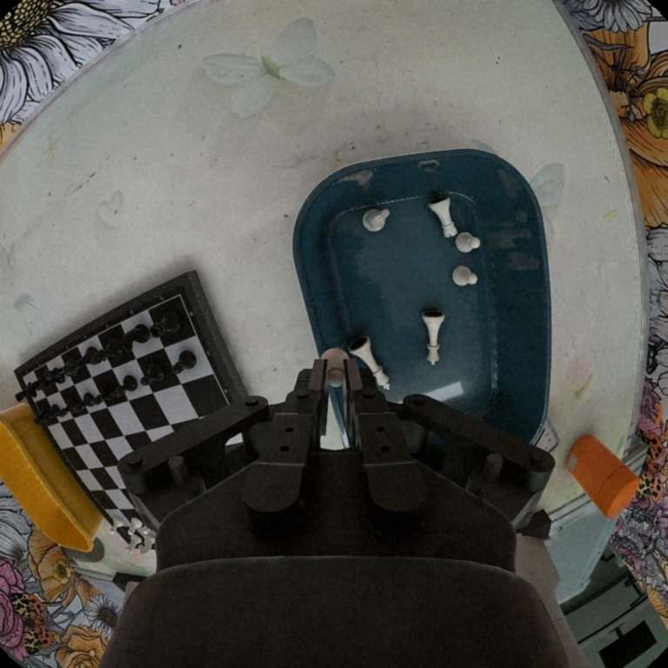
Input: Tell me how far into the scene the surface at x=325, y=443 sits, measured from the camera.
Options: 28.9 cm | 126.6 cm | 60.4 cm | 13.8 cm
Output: 28.9 cm
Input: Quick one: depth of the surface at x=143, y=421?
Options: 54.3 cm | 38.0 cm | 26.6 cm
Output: 26.6 cm
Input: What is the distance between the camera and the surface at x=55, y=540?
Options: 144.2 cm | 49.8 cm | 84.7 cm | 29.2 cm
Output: 29.2 cm
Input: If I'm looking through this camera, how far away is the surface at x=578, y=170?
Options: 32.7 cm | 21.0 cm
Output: 21.0 cm
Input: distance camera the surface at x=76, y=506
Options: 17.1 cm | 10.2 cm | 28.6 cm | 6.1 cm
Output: 28.6 cm
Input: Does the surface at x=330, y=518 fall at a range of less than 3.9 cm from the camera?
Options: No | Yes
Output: No
